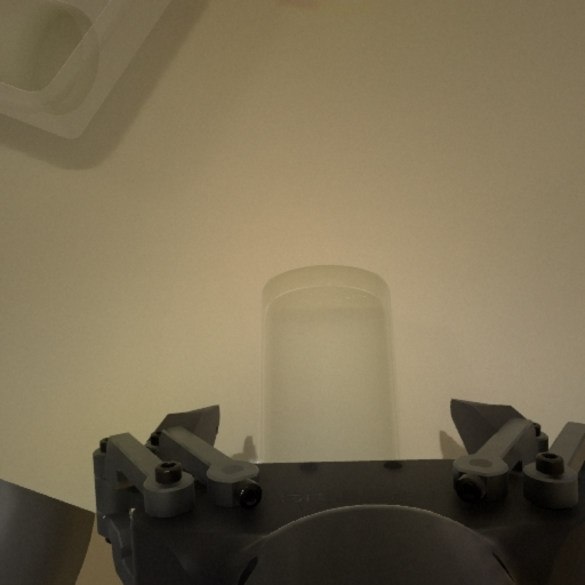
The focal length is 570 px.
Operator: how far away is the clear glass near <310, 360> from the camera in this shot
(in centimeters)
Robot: That's 23.5 cm.
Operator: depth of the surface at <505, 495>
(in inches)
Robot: 4.6 in or so.
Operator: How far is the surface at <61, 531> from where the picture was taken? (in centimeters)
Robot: Approximately 74.5 cm.
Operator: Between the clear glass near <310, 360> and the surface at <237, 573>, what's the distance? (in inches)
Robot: I get 5.6 in.
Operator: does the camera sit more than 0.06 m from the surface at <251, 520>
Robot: Yes.
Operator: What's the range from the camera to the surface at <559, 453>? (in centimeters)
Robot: The surface at <559, 453> sits about 12.5 cm away.
